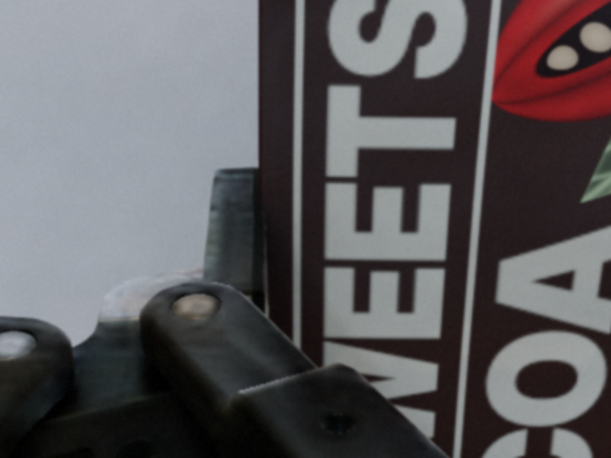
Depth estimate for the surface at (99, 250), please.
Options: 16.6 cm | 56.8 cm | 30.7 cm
30.7 cm

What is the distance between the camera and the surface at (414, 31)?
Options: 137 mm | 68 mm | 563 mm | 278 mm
137 mm

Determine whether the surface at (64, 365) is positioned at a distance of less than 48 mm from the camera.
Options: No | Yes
No

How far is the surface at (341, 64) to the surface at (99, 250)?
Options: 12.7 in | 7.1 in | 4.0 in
7.1 in

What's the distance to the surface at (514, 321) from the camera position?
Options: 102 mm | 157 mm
157 mm

